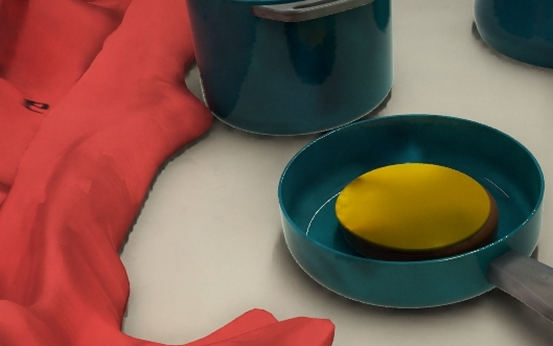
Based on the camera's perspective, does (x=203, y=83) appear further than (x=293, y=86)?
Yes

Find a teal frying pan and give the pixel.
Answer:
(441, 136)

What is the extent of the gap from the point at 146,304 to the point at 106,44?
20.5 cm

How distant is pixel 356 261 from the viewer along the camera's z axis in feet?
1.385

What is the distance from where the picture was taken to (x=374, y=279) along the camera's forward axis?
424 mm

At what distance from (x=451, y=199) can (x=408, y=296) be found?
63 millimetres

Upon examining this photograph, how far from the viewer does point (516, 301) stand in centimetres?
43.7

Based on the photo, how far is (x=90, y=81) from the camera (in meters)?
0.586

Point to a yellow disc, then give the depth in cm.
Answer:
[397,205], 46.9 cm

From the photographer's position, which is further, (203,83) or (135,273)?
(203,83)

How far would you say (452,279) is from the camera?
0.421m

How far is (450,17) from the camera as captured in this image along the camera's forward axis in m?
0.660

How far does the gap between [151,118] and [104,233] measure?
0.104m

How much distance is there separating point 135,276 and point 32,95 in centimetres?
18.8

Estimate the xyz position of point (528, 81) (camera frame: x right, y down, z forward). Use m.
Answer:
(0.137, -0.051, 0.584)

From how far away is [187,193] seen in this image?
1.721 feet

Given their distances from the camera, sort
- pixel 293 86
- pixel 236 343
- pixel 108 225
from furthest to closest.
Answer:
1. pixel 293 86
2. pixel 108 225
3. pixel 236 343

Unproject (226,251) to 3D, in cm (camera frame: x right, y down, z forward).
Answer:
(-2.3, 3.6, 48.3)

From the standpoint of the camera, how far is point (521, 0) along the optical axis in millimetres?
584
